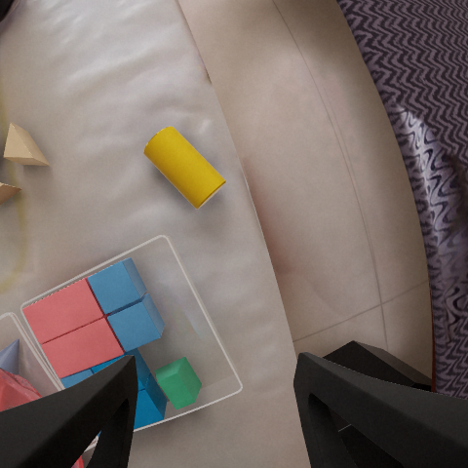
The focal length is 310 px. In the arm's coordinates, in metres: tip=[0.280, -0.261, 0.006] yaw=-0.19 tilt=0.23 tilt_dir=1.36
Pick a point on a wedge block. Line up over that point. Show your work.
Wedge block: at (17, 137)
Where the gripper would land: (209, 319)
Offset right in the image ~ -0.099 m
Offset up in the image ~ 0.094 m
Image right, in the arm's axes = (cos(yaw), sin(yaw)) = (cos(-0.19), sin(-0.19)) = (0.982, -0.189)
Image up, in the arm's axes = (-sin(yaw), cos(yaw)) = (0.189, 0.982)
Move = offset right * image right + offset up * image up = -0.099 * (0.982, -0.189) + 0.094 * (0.189, 0.982) = (-0.079, 0.111) m
New position = tip + move = (0.280, -0.261) + (-0.079, 0.111) = (0.201, -0.150) m
Distance to move = sqrt((-0.079)**2 + 0.111**2) = 0.136 m
Already lined up (within 0.02 m)? 0.136 >= 0.02, so no
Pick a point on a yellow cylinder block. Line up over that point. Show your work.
Yellow cylinder block: at (182, 167)
Where the gripper would land: (209, 319)
Offset right in the image ~ -0.012 m
Offset up in the image ~ 0.074 m
Image right, in the arm's axes = (cos(yaw), sin(yaw)) = (cos(-0.19), sin(-0.19)) = (0.982, -0.189)
Image up, in the arm's axes = (-sin(yaw), cos(yaw)) = (0.189, 0.982)
Move = offset right * image right + offset up * image up = -0.012 * (0.982, -0.189) + 0.074 * (0.189, 0.982) = (0.002, 0.075) m
New position = tip + move = (0.280, -0.261) + (0.002, 0.075) = (0.282, -0.186) m
Distance to move = sqrt(0.002**2 + 0.075**2) = 0.075 m
Already lined up (within 0.02 m)? 0.075 >= 0.02, so no
